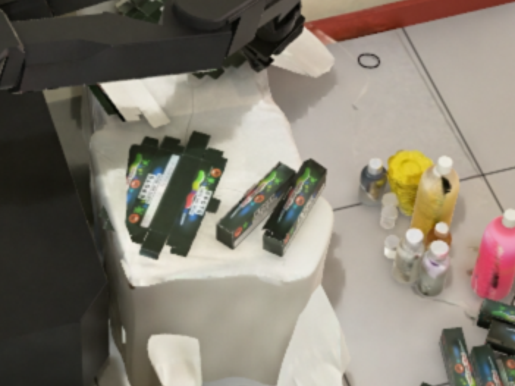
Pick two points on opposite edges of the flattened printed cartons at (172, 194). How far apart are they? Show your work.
Actual size: about 13.7 cm
Edges: (126, 193), (212, 196)
Size in the image = sqrt((212 - 126)^2 + (196 - 193)^2) = 86 px
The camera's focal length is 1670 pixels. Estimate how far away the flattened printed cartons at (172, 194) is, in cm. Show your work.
Depth = focal length * actual size / size in the image = 1670 * 13.7 / 86 = 266.0 cm
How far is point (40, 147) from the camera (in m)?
2.78
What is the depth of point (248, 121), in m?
2.74
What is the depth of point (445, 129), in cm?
312.7
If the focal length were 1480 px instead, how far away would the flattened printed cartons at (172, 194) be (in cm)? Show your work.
Depth = focal length * actual size / size in the image = 1480 * 13.7 / 86 = 235.8 cm
